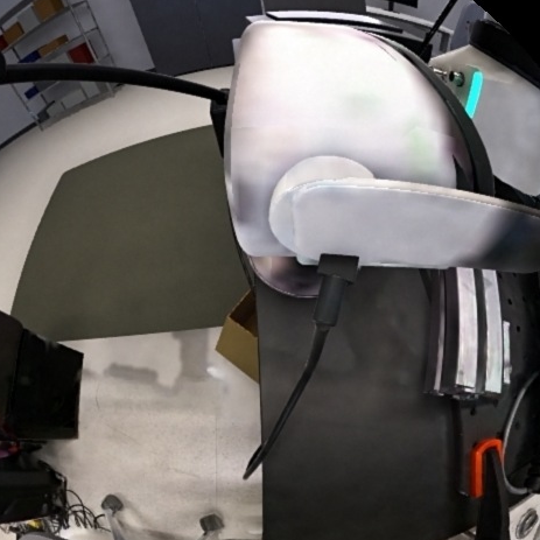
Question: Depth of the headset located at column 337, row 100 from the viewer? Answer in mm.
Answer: 60 millimetres.

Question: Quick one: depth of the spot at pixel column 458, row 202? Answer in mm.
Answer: 54 millimetres.

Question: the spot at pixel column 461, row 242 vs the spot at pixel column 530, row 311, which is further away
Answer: The spot at pixel column 530, row 311.

